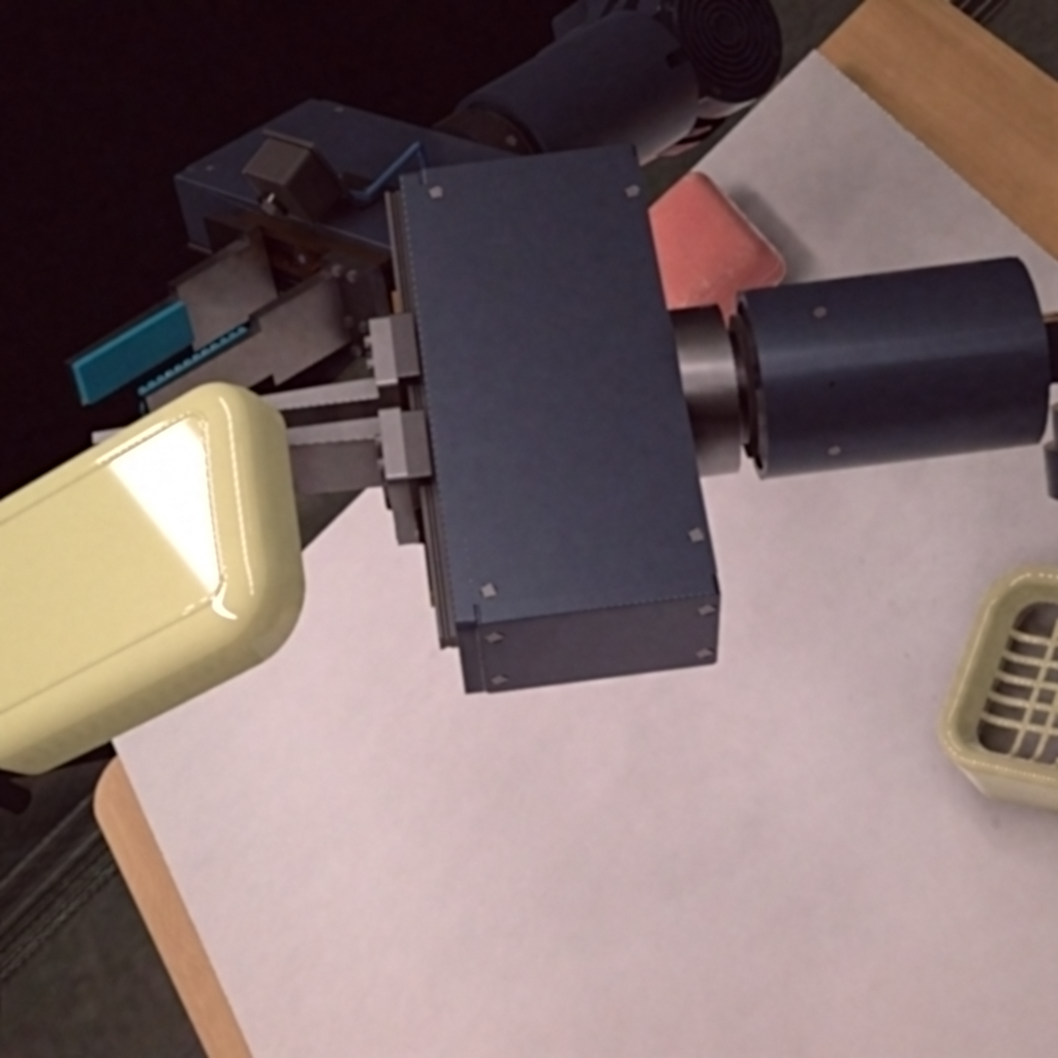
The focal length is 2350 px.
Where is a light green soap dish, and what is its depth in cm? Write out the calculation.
Location: (1007, 775)
Endpoints: (998, 577), (998, 801)
Apparent size = 801 − 577 = 224 px
True size ≈ 8.6 cm
Depth = focal length × true size / apparent size = 2350 × 8.6 / 224 = 90.2 cm
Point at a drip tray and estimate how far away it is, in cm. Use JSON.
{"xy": [199, 481], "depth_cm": 64.2}
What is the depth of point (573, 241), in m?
0.701
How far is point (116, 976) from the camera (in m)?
2.105
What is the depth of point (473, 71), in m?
2.260
